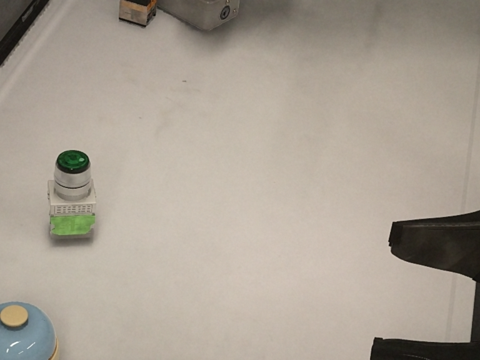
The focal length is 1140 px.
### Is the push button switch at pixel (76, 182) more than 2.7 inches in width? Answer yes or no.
no

